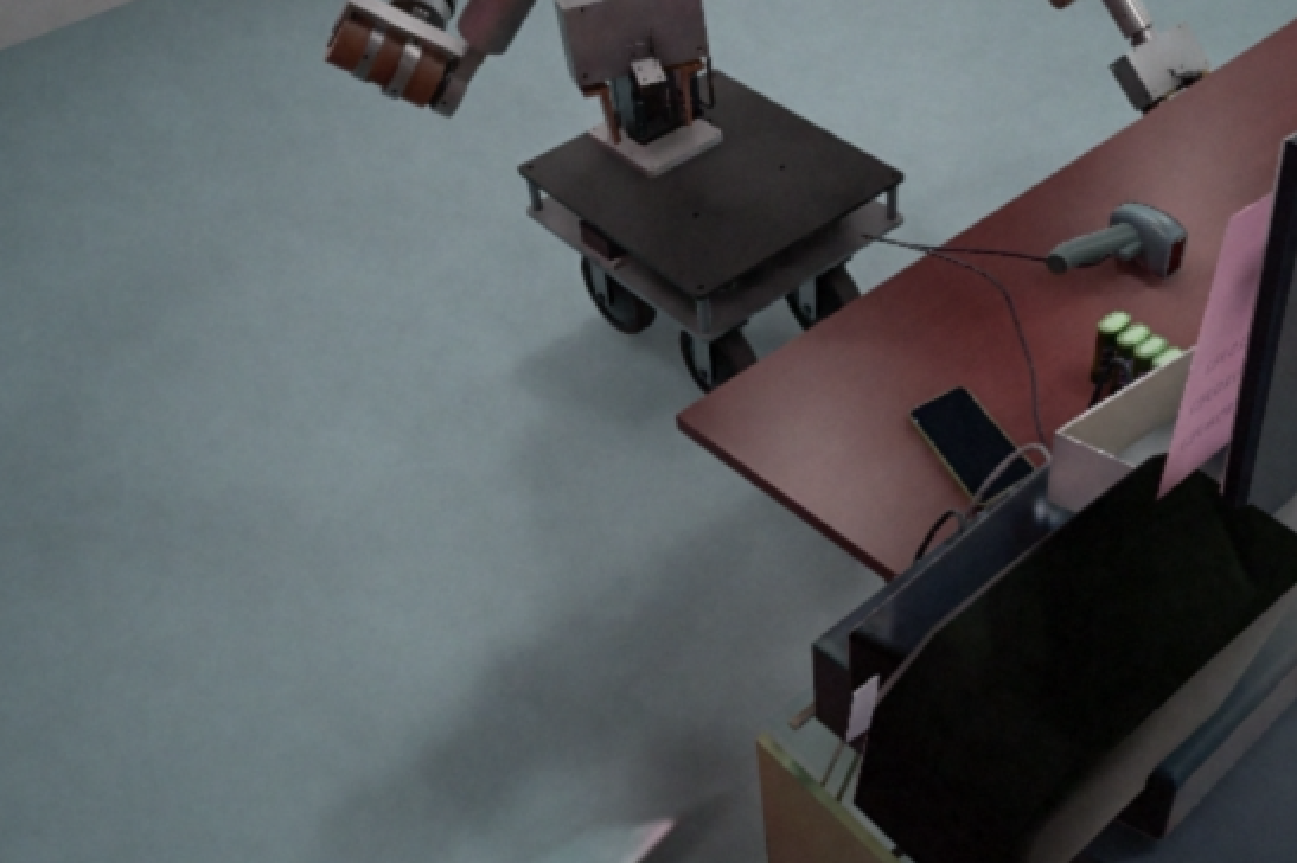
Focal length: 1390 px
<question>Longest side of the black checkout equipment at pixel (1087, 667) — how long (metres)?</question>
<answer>It comes to about 0.31 metres.</answer>
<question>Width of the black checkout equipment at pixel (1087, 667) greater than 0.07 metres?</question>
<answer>yes</answer>
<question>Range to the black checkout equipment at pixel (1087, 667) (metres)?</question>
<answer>It's 0.82 metres away.</answer>
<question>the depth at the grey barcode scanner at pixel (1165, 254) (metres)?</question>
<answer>1.58 metres.</answer>
